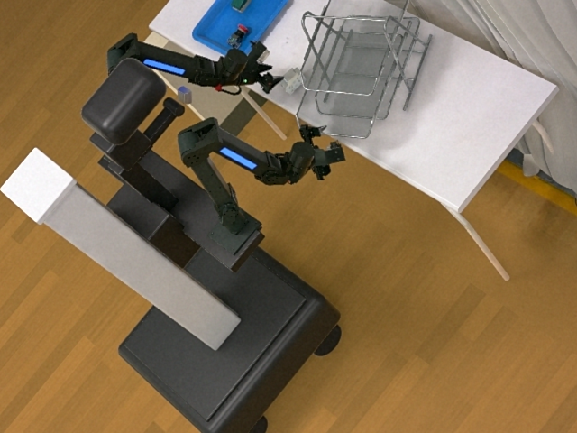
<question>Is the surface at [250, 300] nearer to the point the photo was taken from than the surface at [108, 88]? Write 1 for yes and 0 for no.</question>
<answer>0</answer>
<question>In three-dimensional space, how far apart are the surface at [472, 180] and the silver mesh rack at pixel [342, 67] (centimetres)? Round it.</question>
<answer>roughly 51 cm</answer>
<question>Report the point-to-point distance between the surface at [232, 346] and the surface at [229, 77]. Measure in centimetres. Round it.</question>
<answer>roughly 91 cm</answer>
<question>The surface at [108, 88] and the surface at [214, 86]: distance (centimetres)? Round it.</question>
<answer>roughly 36 cm</answer>
